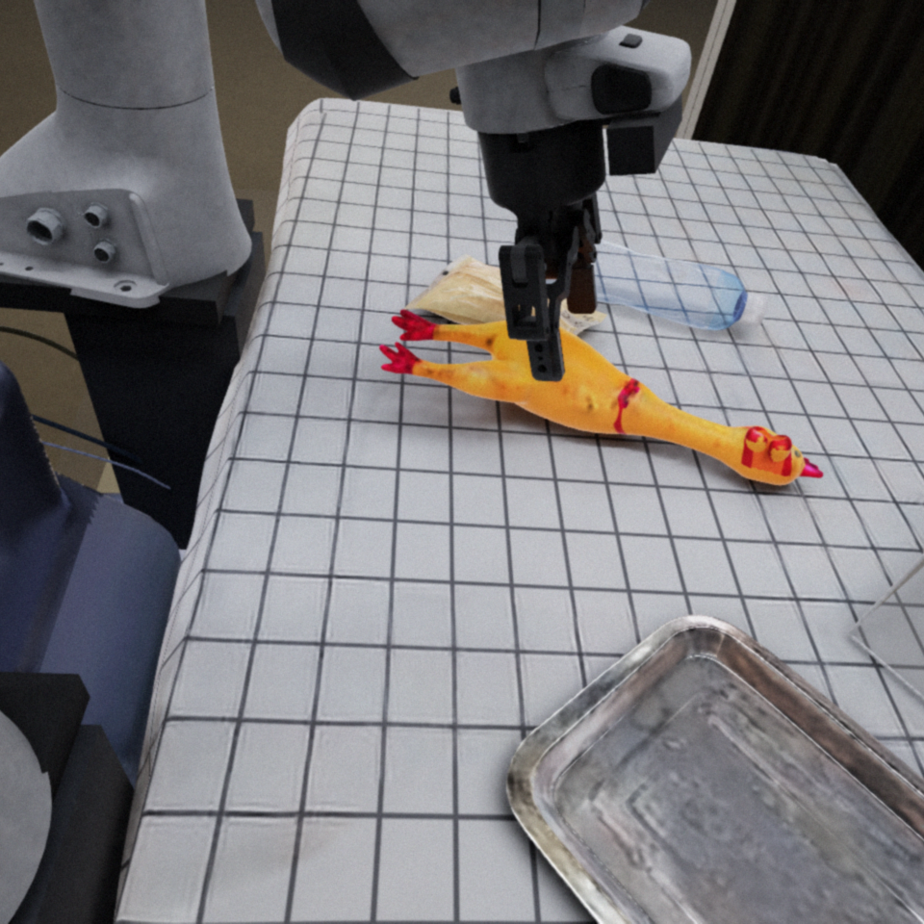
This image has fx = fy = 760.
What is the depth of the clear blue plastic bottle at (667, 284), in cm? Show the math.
Actual size ≈ 5.2 cm
Edge pixels: (660, 316), (674, 258)
Apparent size = sqrt((674 - 660)^2 + (316 - 258)^2) = 60 px
Depth = focal length * actual size / apparent size = 760 * 5.2 / 60 = 65.9 cm
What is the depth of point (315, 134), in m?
0.898
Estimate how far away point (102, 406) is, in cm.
70.6
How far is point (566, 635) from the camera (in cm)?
46.2
